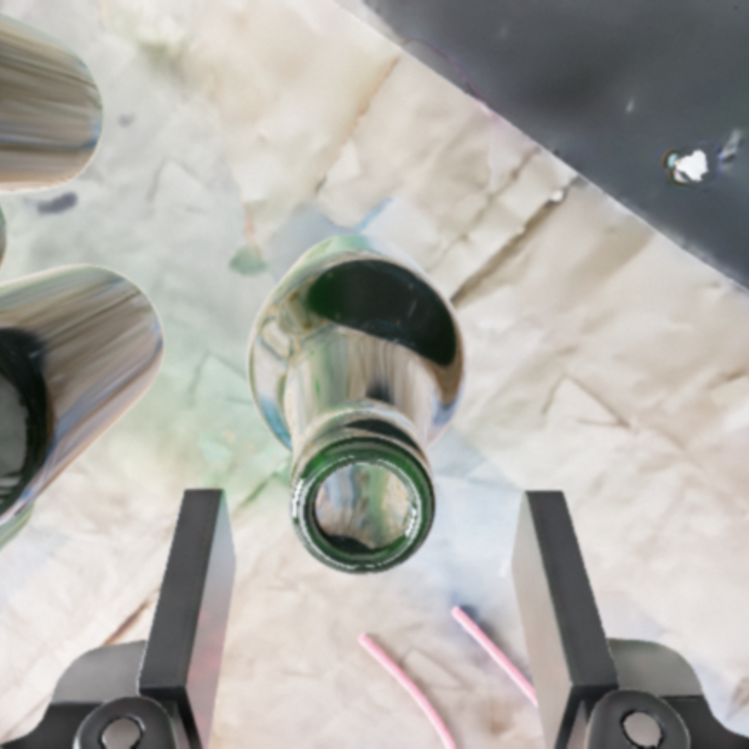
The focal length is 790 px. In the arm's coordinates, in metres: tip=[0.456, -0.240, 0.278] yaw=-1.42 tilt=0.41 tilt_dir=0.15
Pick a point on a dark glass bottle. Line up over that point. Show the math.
Dark glass bottle: at (384, 354)
Spot straight below the gripper: (365, 300)
Offset right in the picture ≈ 0.004 m
Offset up in the picture ≈ 0.017 m, after correcting for the viewing angle (in raw pixels, the point is below the landing spot)
Picture right, in the arm's axes = (cos(yaw), sin(yaw)) = (cos(-1.42), sin(-1.42)) = (0.150, -0.989)
Picture up, in the arm's axes = (-sin(yaw), cos(yaw)) = (0.989, 0.150)
Move = offset right × picture right + offset up × picture up = 0.004 × (0.150, -0.989) + 0.017 × (0.989, 0.150) = (0.017, -0.001) m
Target = tip + move = (0.456, -0.240) + (0.017, -0.001) = (0.473, -0.241) m
Length of the move = √(0.017² + (-0.001)²) = 0.017 m
Lined up already (within 0.02 m)? 0.017 < 0.02, so yes
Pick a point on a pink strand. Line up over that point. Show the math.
Pink strand: at (410, 683)
Spot straight below the gripper: (365, 300)
Offset right in the picture ≈ 0.023 m
Offset up in the picture ≈ -0.212 m
Picture right, in the arm's axes = (cos(yaw), sin(yaw)) = (cos(-1.42), sin(-1.42)) = (0.150, -0.989)
Picture up, in the arm's axes = (-sin(yaw), cos(yaw)) = (0.989, 0.150)
Move = offset right × picture right + offset up × picture up = 0.023 × (0.150, -0.989) + (-0.212) × (0.989, 0.150) = (-0.206, -0.055) m
Target = tip + move = (0.456, -0.240) + (-0.206, -0.055) = (0.250, -0.295) m
Length of the move = √((-0.206)² + (-0.055)²) = 0.213 m
Lined up already (within 0.02 m)? 0.213 ≥ 0.02, so no
